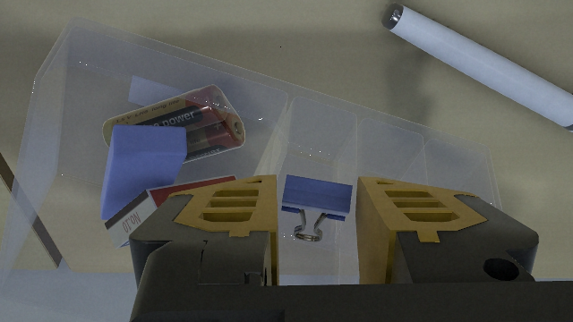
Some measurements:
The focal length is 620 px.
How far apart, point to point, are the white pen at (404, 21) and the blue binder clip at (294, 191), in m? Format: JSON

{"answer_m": 0.069}

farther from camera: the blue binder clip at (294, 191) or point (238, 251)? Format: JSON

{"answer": "blue binder clip at (294, 191)"}

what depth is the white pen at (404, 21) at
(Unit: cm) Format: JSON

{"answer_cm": 20.0}

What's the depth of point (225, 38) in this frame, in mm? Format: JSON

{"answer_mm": 222}

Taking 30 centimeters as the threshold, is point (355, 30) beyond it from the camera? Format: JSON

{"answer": false}

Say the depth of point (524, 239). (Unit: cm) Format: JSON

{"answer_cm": 11.1}

